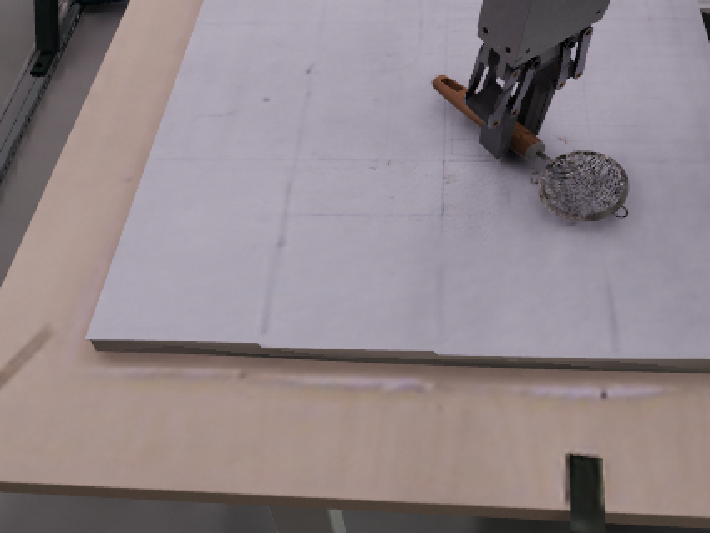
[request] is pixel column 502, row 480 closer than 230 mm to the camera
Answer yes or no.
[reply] no
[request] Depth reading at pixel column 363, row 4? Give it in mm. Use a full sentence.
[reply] Seen from the camera, pixel column 363, row 4 lies at a depth of 873 mm.
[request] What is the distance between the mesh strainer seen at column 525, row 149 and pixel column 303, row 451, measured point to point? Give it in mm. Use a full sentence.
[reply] The real-world distance between the mesh strainer seen at column 525, row 149 and pixel column 303, row 451 is approximately 299 mm.
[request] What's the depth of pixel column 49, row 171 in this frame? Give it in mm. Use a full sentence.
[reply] The photo places pixel column 49, row 171 at a depth of 1688 mm.
